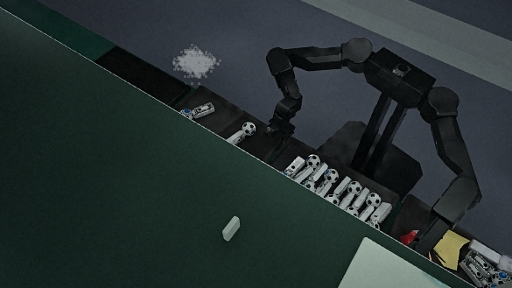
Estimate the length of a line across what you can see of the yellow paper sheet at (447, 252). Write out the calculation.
True span ~ 14.6 cm
Opposite edges: (442, 264), (456, 233)
Span in pixels = sqrt((456 - 442)**2 + (264 - 233)**2) = 34 px
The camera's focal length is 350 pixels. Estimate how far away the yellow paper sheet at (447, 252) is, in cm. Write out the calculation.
Depth = focal length * true span / span in pixels = 350 * 14.6 / 34 = 150.3 cm
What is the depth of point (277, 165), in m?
1.61
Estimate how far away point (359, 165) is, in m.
2.19
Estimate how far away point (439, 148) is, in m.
1.29
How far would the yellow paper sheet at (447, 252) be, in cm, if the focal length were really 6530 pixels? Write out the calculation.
Depth = focal length * true span / span in pixels = 6530 * 14.6 / 34 = 2804.1 cm
